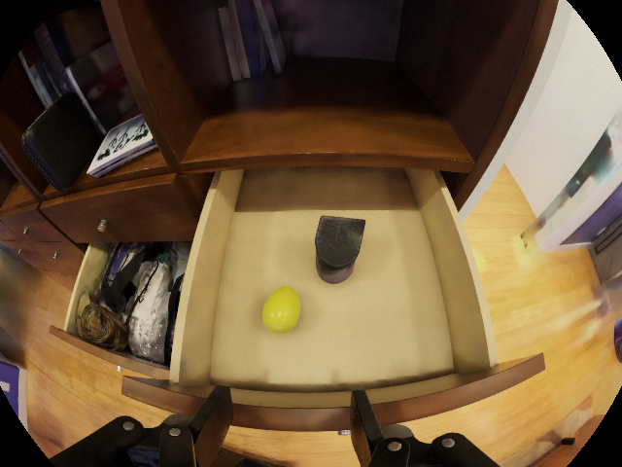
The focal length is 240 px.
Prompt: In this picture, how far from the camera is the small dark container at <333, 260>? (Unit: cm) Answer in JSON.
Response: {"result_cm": 24}

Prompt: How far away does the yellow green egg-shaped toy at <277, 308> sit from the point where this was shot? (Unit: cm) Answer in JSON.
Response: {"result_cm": 22}

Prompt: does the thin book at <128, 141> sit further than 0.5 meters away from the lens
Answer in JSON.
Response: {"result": false}

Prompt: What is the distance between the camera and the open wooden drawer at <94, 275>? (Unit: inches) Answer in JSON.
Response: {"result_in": 14}

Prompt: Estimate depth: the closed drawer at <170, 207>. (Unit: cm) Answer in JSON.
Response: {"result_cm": 26}

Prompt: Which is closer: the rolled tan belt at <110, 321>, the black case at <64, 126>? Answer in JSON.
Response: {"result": "black case"}

